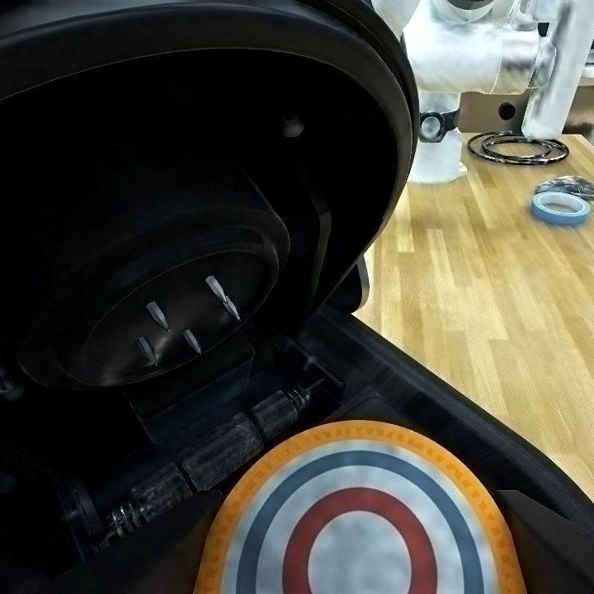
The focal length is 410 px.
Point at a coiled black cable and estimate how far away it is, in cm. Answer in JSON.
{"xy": [526, 161], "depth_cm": 94.5}
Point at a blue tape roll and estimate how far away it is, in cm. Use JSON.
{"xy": [549, 196], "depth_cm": 79.4}
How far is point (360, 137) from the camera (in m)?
0.084
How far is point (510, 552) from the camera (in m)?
0.065
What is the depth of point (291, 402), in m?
0.124
